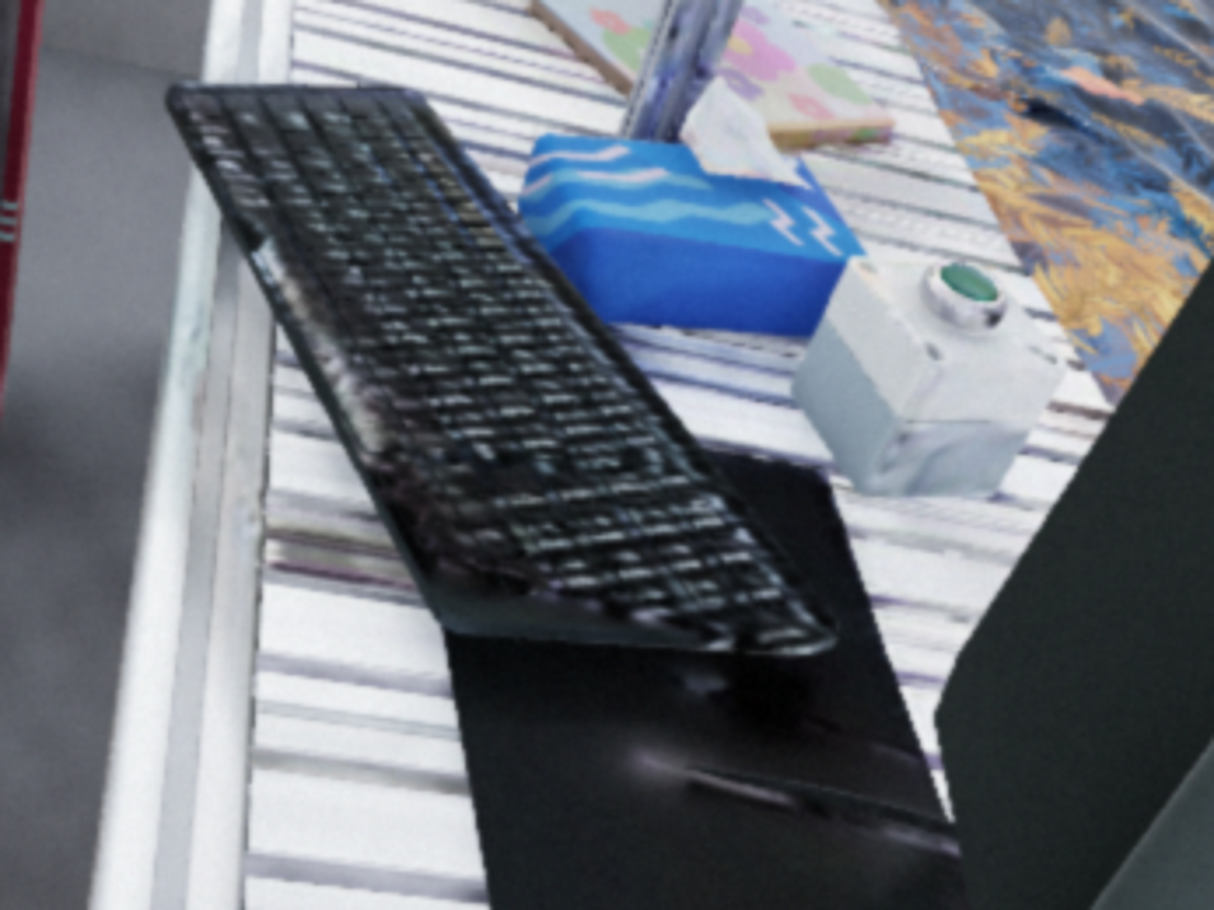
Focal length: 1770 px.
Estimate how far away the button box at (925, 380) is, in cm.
70.7
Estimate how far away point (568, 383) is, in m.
0.667
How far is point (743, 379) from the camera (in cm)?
75.3
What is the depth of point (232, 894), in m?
0.486
